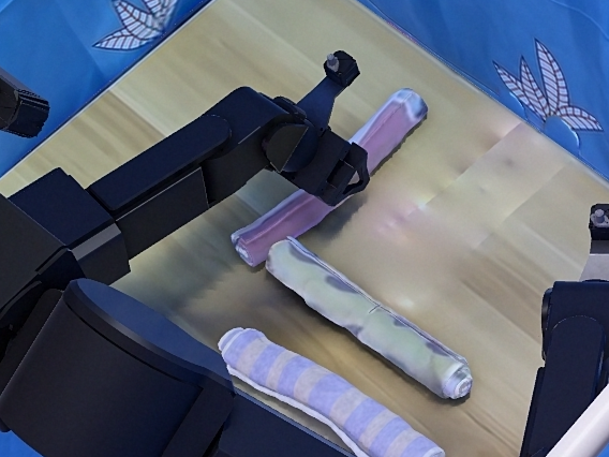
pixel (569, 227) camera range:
2.16 m
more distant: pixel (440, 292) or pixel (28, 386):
Pixel (440, 292)
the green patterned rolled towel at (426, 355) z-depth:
2.07 m
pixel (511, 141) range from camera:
2.24 m
